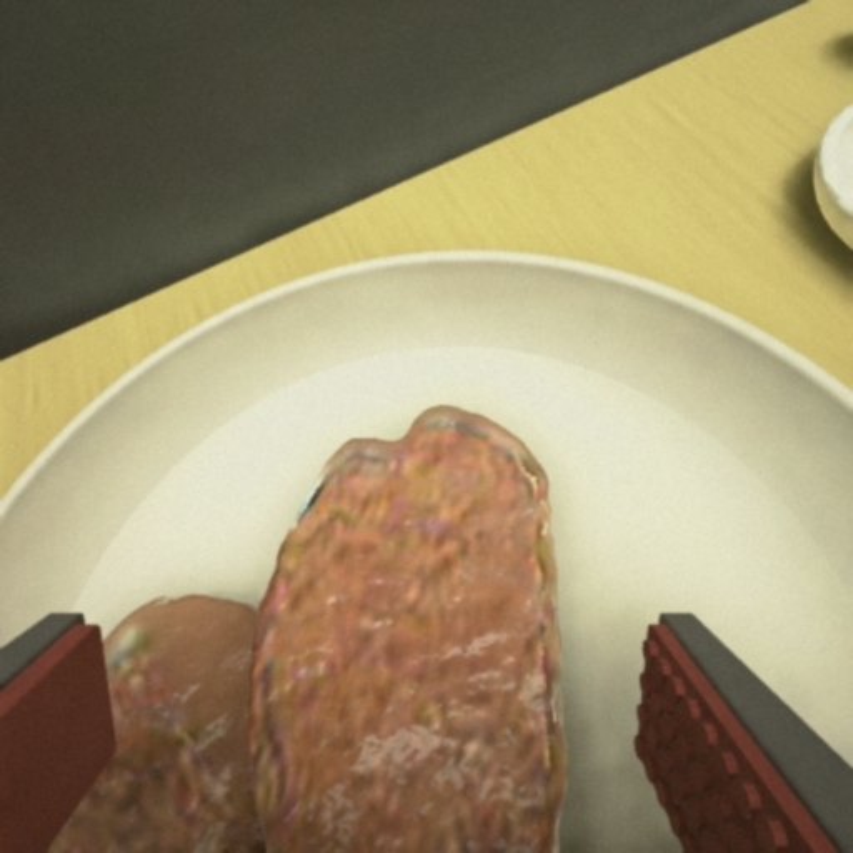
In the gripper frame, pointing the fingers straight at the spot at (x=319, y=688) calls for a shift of 0.013 metres to the left and 0.018 metres down.
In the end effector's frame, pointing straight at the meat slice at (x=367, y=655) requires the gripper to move down.
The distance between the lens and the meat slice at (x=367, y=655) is 0.108 metres.
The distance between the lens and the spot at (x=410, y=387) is 0.159 metres.
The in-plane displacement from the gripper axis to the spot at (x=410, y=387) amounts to 0.003 metres to the right and 0.032 metres up.
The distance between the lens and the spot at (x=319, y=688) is 0.106 metres.
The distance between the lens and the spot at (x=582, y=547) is 0.131 metres.
